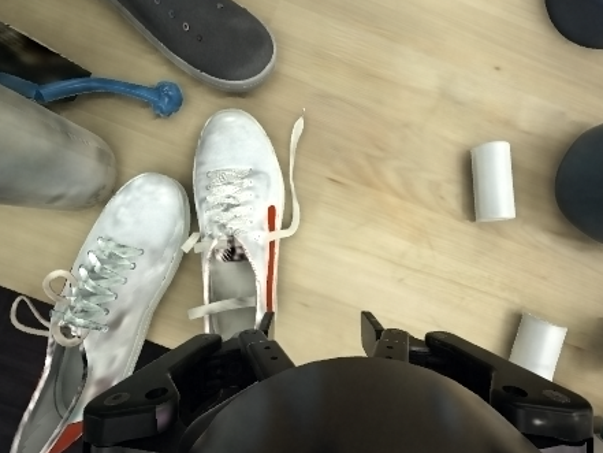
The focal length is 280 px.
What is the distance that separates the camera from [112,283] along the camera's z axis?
0.23 metres

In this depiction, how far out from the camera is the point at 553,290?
30.8 cm

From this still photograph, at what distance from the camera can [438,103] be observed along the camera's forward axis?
31.4cm

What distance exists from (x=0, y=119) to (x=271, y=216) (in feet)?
0.62

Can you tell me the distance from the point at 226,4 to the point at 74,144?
192mm

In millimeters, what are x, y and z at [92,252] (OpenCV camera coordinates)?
(-179, 22, 241)

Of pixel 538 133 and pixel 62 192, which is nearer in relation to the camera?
pixel 62 192

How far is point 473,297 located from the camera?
30.4 cm

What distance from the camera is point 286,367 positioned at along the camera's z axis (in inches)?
3.52

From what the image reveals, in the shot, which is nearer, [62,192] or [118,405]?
[118,405]

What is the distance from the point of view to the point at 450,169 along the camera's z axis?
1.018 ft

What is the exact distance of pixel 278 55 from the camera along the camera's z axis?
1.015 feet

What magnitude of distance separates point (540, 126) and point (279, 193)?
0.31 metres

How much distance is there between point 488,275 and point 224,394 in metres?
1.14

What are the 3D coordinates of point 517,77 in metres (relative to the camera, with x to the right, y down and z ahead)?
(0.251, -0.173, 0.319)

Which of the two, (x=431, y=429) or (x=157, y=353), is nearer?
(x=431, y=429)

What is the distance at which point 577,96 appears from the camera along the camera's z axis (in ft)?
1.05
